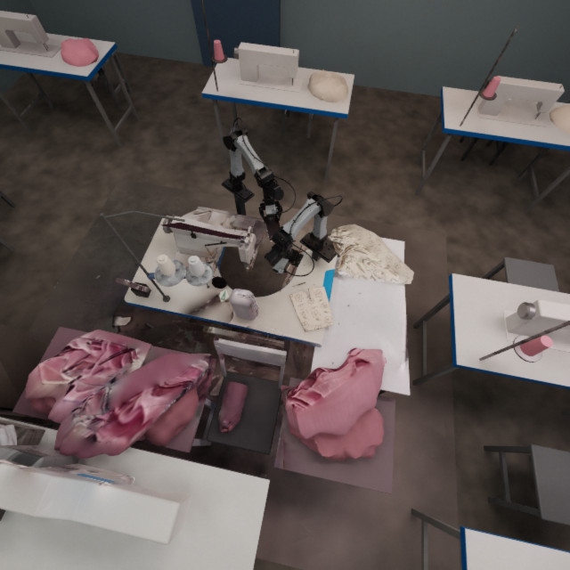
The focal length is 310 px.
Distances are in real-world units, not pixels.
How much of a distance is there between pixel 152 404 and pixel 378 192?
2710 mm

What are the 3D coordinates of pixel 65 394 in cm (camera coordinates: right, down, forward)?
(-100.0, 49.7, 142.1)

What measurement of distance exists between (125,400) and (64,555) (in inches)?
23.05

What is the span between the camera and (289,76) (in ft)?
8.252

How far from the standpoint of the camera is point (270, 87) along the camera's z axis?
2.586 m

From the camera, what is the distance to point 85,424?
50.75 inches

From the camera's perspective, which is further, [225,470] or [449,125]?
[449,125]

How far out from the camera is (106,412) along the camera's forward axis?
4.377 feet

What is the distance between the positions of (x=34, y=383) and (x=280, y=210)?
4.684 feet

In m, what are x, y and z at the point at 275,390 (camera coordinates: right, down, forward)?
(-0.054, 0.608, 1.799)

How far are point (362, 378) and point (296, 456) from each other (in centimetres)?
49.7

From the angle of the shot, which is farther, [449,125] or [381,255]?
[449,125]

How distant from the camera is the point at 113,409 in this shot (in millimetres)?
1356

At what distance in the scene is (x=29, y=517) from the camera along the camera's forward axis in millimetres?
1265

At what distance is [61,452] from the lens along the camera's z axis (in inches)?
49.55

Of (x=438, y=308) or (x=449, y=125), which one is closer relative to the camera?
(x=438, y=308)

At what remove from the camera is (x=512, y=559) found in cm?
123.4
